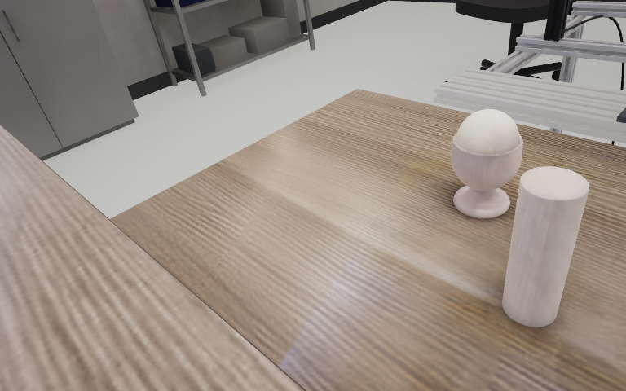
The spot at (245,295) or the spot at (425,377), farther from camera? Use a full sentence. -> Between the spot at (245,295) and the spot at (425,377), the greater distance from the camera belongs to the spot at (245,295).
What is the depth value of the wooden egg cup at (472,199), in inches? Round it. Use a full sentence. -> The distance between the lens and the wooden egg cup at (472,199) is 13 inches.
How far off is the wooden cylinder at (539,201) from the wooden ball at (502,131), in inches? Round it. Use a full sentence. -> The 3D distance between the wooden ball at (502,131) and the wooden cylinder at (539,201) comes to 4 inches.
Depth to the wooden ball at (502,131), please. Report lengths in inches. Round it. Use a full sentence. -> Measured from the camera, the wooden ball at (502,131) is 11 inches away.
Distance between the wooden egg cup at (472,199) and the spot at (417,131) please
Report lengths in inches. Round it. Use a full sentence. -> The direct distance between the wooden egg cup at (472,199) and the spot at (417,131) works out to 6 inches.
